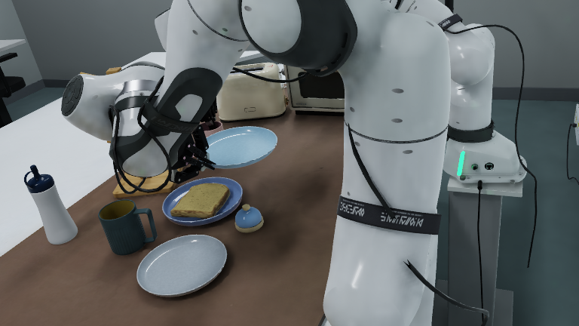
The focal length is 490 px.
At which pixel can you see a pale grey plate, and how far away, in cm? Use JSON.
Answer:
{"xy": [177, 269], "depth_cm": 101.6}

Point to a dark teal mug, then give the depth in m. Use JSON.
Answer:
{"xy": [121, 232], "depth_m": 1.057}

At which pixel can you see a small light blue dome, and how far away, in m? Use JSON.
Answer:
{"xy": [254, 222], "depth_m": 1.096}

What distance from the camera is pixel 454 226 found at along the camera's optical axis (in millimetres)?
1444

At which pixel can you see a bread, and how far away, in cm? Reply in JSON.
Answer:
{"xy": [194, 201], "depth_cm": 120.0}

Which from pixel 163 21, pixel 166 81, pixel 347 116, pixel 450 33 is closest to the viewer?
pixel 347 116

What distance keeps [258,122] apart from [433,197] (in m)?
1.148

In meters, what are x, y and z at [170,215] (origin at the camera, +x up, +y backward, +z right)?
(-0.127, -1.188, -0.287)

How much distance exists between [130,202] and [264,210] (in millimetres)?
307

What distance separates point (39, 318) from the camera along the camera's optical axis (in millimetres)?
949

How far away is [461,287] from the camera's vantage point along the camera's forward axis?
1.544 m

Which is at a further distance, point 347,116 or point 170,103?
point 170,103

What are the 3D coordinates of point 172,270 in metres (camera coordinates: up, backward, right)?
(-0.222, -1.014, -0.242)

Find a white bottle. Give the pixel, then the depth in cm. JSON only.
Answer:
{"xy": [60, 218], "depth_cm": 114.4}

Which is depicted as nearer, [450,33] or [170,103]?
[170,103]

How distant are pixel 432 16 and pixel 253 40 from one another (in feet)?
2.830

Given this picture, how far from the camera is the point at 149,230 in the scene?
116.4 cm

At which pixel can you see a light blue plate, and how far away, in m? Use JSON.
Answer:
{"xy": [238, 146], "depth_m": 1.125}

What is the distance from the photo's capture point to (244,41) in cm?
59.8

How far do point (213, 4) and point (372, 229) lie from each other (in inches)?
11.87

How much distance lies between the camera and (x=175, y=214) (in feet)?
3.858

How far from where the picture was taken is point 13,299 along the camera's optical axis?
101.1cm

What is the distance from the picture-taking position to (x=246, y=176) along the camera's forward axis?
1329 millimetres
